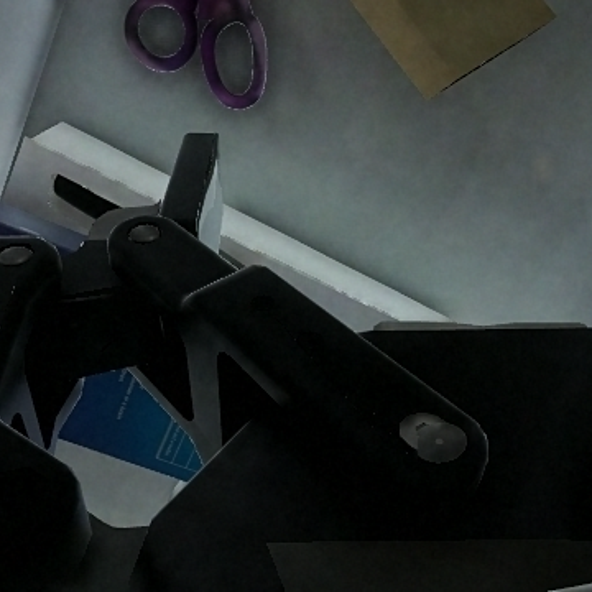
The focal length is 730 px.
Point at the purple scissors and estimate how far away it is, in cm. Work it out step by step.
Location: (231, 13)
Edges: (133, 55), (266, 55)
Size in the image = 266 − 133 = 133 px
Physical size ≈ 5.3 cm
Depth = focal length × physical size ÷ size in the image = 730 × 5.3 ÷ 133 = 29.1 cm
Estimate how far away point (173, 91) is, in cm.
31.6
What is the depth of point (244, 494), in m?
0.076
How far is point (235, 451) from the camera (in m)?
0.081
